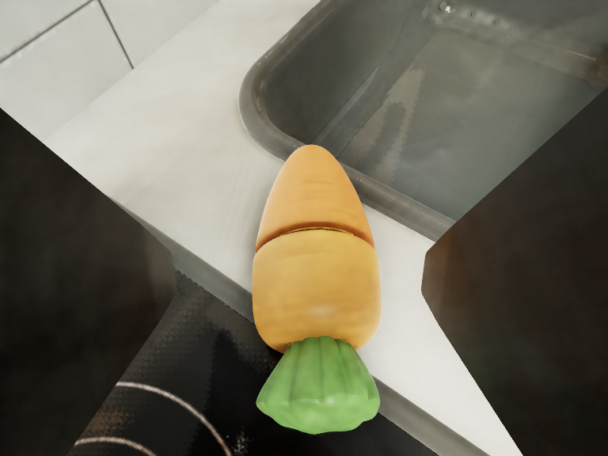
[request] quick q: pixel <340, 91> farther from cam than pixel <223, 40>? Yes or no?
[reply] Yes.
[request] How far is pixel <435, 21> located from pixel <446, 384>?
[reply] 269 mm.
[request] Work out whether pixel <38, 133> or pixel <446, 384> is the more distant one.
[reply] Pixel <38, 133>.
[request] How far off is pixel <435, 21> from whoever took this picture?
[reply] 288 mm.
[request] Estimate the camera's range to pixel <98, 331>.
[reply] 65 mm.
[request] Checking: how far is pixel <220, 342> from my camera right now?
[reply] 124 mm.
